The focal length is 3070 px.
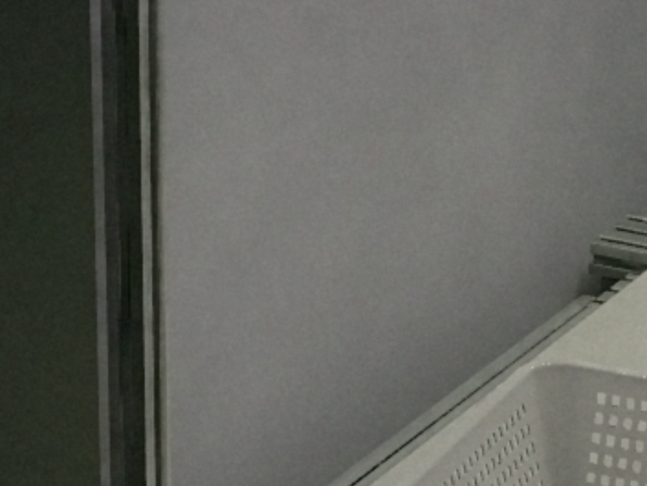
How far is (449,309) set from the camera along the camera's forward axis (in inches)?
96.45

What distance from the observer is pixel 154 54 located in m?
1.918

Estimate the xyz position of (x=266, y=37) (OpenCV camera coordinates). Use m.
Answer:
(-0.039, -0.141, 2.107)

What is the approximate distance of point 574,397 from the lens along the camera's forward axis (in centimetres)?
212.5

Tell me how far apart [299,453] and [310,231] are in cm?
17.1

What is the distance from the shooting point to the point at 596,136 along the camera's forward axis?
8.694 ft

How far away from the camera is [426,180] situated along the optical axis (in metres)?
2.369

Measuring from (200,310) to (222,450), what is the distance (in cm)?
11.9

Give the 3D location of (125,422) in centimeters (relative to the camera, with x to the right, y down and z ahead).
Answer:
(-12.9, 11.7, 200.5)

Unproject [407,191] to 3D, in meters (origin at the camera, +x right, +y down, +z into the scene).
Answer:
(0.064, -0.039, 2.344)

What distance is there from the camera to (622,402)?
2.111 metres

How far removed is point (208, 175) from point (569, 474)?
328 millimetres

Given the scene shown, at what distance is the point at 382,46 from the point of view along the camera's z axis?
7.421ft

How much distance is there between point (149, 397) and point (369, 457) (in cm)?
39.0

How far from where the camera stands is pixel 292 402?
2239mm

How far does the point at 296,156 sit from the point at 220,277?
0.118 m

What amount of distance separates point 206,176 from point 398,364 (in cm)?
37.2

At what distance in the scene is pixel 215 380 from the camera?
6.993 feet
